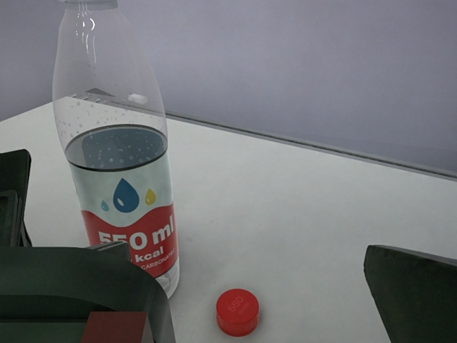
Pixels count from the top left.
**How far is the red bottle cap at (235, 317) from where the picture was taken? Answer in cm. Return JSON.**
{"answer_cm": 25.7}

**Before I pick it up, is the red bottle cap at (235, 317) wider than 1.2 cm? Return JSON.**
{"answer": true}

